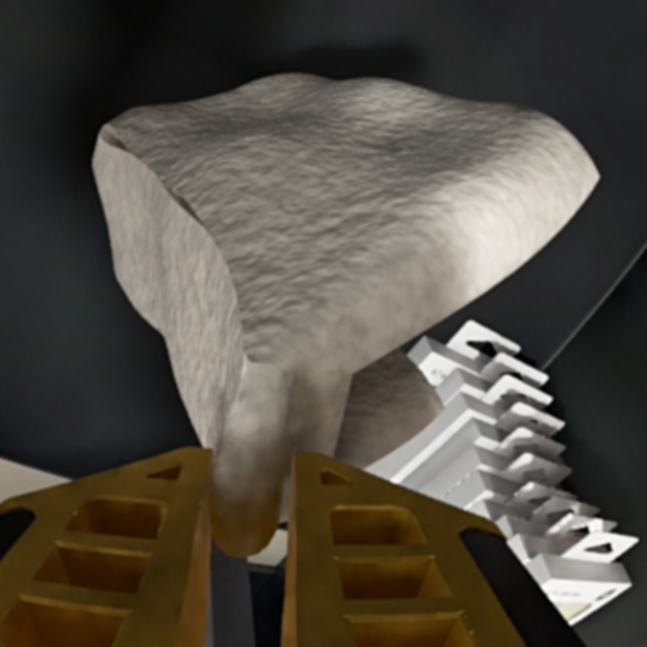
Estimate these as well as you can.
**How far is the white phone case box @ [564, 582] from me, looking through this camera? (in inches) Round it. Digits only.**
10

**Depth-wise, the surface at [26, 520] or the surface at [495, 234]: which comes first?**
surface at [26, 520]

**If I drew a straight line from the surface at [389, 117] to the surface at [173, 491], how long would it be? (in inches) Round it. Digits only.**
4

**Give the depth of the surface at [125, 213] relative to the camera. (in inches) Round it. Digits only.**
6

